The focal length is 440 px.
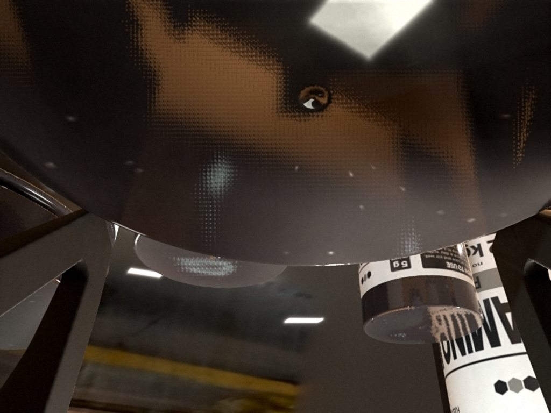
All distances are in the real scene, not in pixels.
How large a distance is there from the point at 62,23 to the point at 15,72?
14 millimetres

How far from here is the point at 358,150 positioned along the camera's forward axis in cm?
8.0

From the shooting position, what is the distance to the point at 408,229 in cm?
10.3

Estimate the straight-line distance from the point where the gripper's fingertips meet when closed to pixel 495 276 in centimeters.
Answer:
32.1

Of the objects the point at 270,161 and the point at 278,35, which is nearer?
the point at 278,35

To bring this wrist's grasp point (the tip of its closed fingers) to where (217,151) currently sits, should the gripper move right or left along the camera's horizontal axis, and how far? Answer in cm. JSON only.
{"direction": "left", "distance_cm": 1.8}

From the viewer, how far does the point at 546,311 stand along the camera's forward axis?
96mm

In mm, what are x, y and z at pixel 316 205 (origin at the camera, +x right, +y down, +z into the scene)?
(9, 0, 95)

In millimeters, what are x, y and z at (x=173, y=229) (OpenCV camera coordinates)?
(-25, 6, 106)

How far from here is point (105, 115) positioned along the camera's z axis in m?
0.075

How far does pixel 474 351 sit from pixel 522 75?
0.351 meters

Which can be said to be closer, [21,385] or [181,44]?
[181,44]

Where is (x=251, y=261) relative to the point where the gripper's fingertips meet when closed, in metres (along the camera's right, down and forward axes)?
(-0.014, 0.010, 0.007)

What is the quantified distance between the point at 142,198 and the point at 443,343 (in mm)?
381

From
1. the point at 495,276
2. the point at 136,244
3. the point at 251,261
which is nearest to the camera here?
the point at 251,261

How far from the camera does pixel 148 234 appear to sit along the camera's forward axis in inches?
4.27

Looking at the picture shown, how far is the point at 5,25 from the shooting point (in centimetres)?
6.1

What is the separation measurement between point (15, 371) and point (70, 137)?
1.95 inches

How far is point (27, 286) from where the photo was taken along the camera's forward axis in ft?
0.256

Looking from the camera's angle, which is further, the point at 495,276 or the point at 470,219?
the point at 495,276

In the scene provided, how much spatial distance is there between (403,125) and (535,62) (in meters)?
0.021

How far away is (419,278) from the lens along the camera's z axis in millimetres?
325

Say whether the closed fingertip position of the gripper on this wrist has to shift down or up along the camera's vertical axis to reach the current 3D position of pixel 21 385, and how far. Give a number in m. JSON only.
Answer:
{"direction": "down", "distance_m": 0.030}

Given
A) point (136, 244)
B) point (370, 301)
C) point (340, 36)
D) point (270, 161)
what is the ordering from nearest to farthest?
point (340, 36) → point (270, 161) → point (136, 244) → point (370, 301)

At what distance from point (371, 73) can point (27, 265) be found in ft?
0.220

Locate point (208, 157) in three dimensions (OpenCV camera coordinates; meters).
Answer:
(-0.013, -0.009, 0.083)

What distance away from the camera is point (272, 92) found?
70mm
